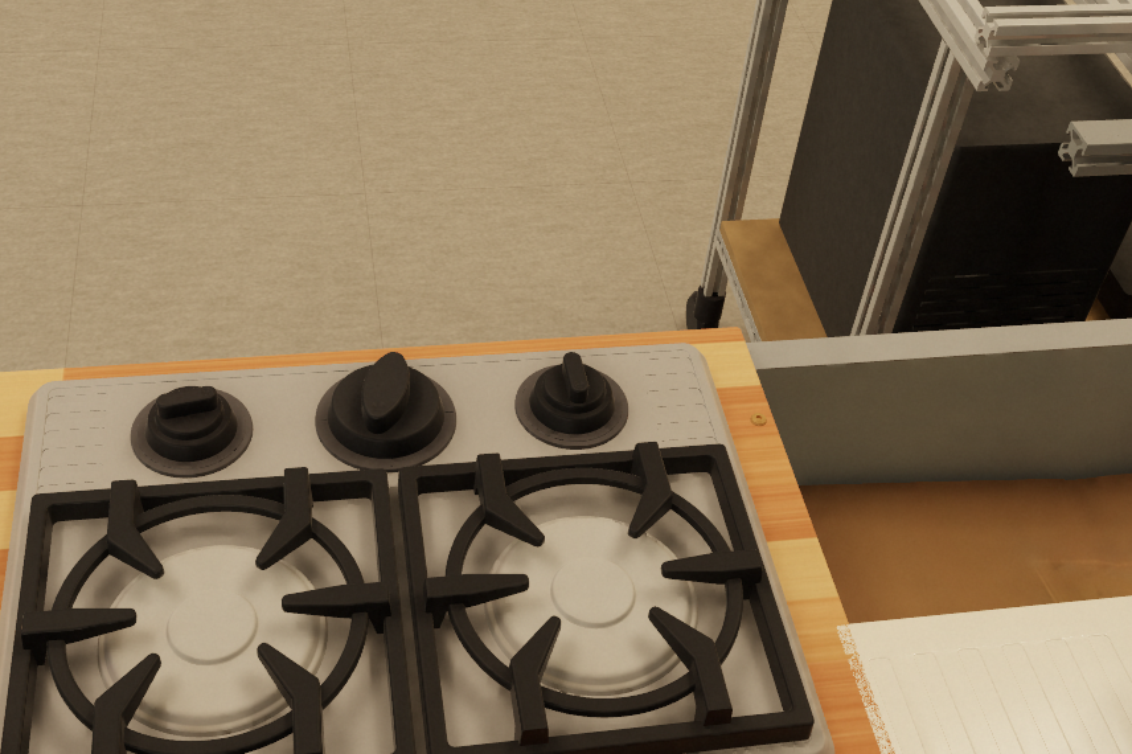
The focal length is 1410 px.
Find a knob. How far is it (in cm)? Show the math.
Location: (204, 425)
Edges: (145, 423), (238, 423)
Apparent size = 238 - 145 = 93 px
Real size ≈ 3.6 cm
Depth = focal length × real size / apparent size = 1410 × 3.6 / 93 = 54.6 cm
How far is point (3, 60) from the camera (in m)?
1.677
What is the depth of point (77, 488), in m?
0.549
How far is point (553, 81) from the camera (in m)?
1.735
